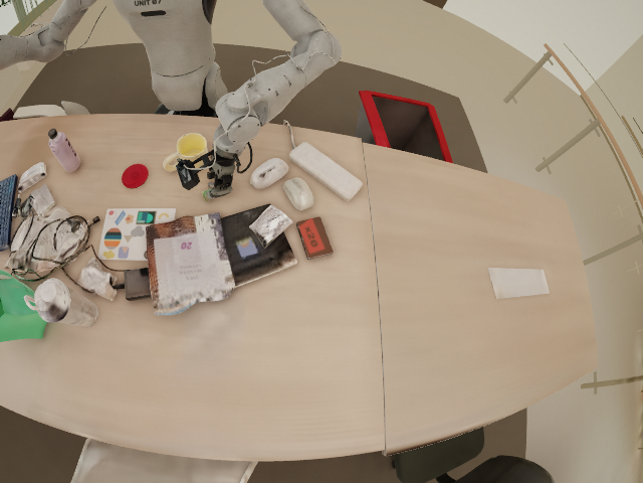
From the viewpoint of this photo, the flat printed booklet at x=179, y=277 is 67.0 centimetres away.
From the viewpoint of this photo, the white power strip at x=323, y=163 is 91.6 centimetres away.
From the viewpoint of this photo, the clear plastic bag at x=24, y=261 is 55.0 centimetres away.
